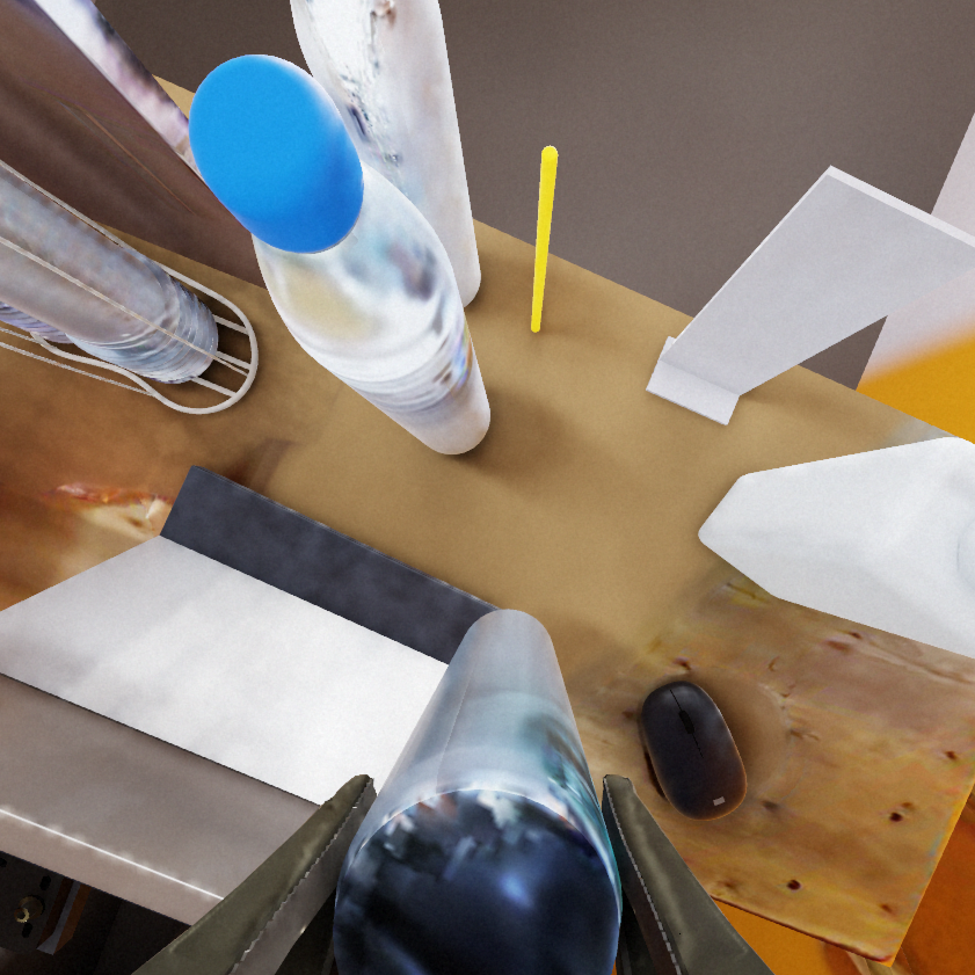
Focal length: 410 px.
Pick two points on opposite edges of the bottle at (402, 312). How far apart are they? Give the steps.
Actual size: about 4.8 cm
Edge pixels: (324, 366), (454, 278)
Apparent size = sqrt((454 - 324)^2 + (366 - 278)^2) = 157 px
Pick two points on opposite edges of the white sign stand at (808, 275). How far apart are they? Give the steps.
Actual size: about 16.0 cm
Edge pixels: (651, 375), (916, 208)
Apparent size = sqrt((916 - 651)^2 + (375 - 208)^2) = 313 px
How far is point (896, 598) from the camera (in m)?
0.159
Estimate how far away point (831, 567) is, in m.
0.174
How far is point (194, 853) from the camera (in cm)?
12.7
